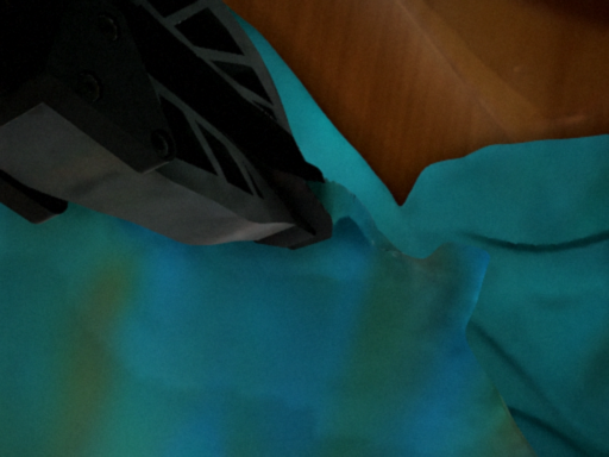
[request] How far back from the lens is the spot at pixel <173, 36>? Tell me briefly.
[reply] Looks like 0.247 m.
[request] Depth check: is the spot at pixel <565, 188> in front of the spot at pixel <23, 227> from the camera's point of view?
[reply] No
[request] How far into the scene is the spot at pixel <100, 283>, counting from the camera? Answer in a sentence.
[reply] I'd estimate 0.291 m.
